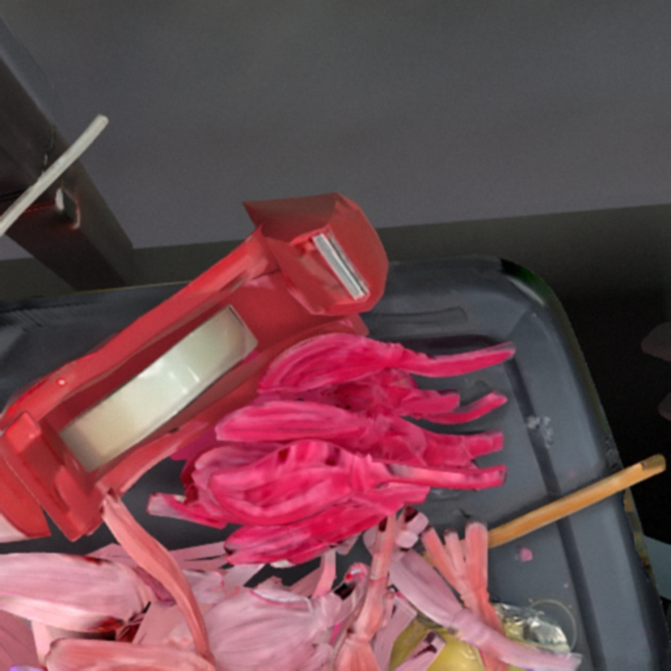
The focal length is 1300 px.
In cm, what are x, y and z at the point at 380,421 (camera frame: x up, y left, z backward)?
(-4.0, -2.1, -60.3)

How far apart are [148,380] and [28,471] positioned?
6.6 centimetres

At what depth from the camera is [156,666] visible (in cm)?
50.9

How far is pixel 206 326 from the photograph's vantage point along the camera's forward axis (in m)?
0.56

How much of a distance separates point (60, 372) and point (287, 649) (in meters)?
0.15

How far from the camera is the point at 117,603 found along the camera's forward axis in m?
0.54

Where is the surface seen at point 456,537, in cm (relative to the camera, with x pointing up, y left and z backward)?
(-10.0, -6.0, -64.3)

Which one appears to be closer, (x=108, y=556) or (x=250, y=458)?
(x=250, y=458)

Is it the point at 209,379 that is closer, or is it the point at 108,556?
the point at 209,379

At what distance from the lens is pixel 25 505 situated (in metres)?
0.57

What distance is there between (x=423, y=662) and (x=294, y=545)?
0.09 metres

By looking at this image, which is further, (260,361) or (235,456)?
(260,361)

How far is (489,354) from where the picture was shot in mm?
602

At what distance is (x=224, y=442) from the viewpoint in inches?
23.88

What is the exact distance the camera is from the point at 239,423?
1.788ft

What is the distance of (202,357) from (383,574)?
13.5cm

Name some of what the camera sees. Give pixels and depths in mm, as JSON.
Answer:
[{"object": "pale pink strip", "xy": [517, 653], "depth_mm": 627}, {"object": "straight orange stick", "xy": [561, 510], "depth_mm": 646}, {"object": "pink pipe cleaner petal", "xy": [270, 497], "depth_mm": 540}, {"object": "red dispenser", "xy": [228, 342], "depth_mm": 564}, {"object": "thin white rod", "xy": [25, 198], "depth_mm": 641}, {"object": "salmon pink strips", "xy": [468, 582], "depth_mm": 637}]

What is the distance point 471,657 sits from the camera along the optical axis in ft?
2.11
